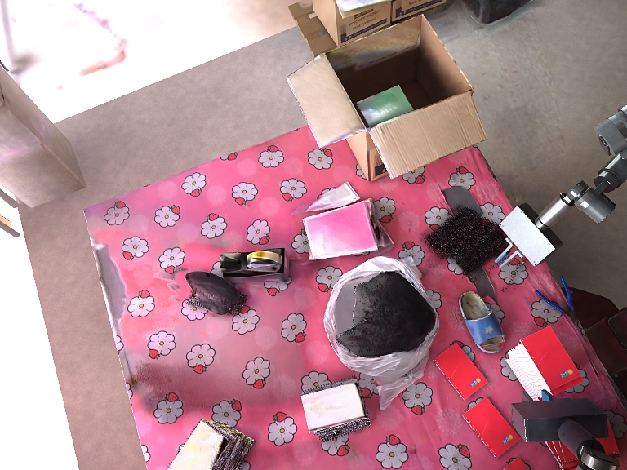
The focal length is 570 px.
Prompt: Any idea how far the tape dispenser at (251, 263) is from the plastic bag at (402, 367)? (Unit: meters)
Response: about 0.50 m

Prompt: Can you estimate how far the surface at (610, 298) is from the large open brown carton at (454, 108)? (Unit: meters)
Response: about 1.38 m

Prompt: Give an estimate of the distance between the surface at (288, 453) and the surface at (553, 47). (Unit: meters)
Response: about 2.43 m

